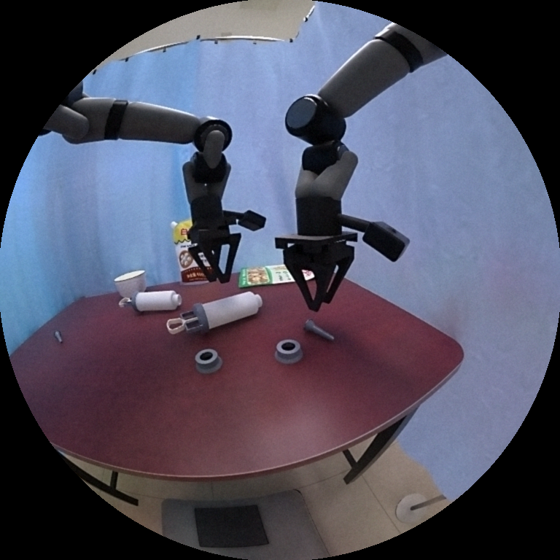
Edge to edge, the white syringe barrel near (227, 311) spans 1.6 in.
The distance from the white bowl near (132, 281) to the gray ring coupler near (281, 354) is 19.9 in.
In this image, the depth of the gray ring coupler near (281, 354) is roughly 9.3 in.
